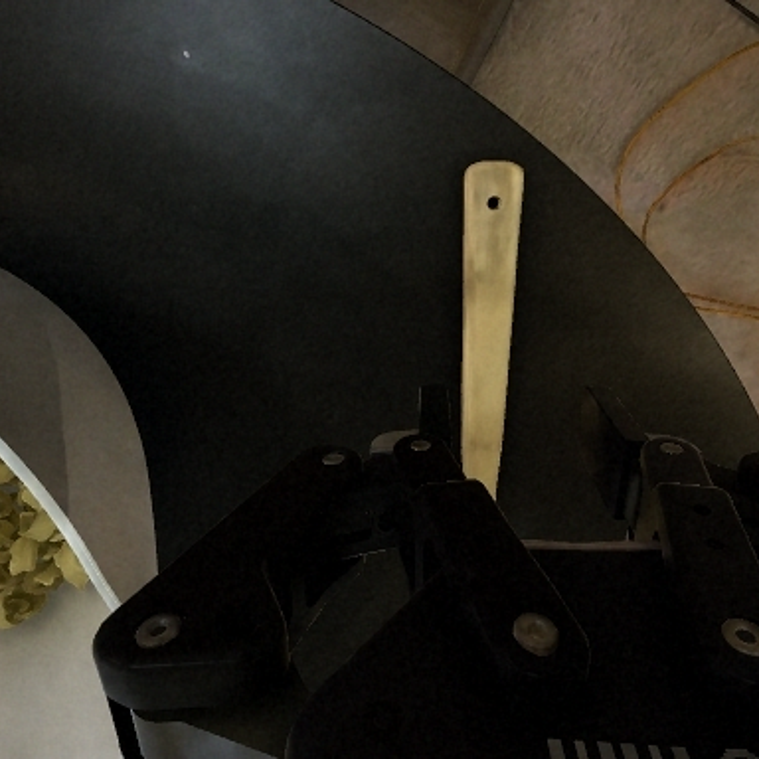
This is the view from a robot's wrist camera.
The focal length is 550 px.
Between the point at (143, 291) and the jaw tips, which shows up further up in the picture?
In the picture, the point at (143, 291) appears further up.
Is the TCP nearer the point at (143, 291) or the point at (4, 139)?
Between the point at (4, 139) and the point at (143, 291), the end-of-arm tool is nearest to the point at (143, 291).
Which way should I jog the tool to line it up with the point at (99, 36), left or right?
The point at (99, 36) lies to the gripper's left.
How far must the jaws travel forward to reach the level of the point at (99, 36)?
Depth-wise, along the approach, the point at (99, 36) lies in front of the fingers by 11.1 centimetres.
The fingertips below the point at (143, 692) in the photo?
No.
